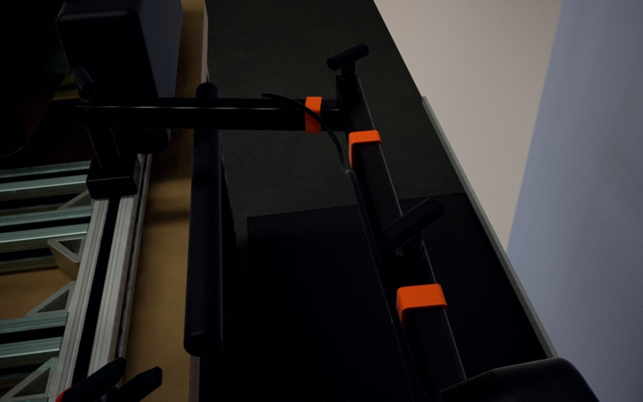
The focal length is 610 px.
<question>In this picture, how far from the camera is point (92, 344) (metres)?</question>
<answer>about 0.46 m</answer>
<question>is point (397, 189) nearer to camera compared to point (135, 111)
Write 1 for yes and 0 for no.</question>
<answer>0</answer>
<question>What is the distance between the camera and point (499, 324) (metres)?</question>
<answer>about 1.41 m</answer>
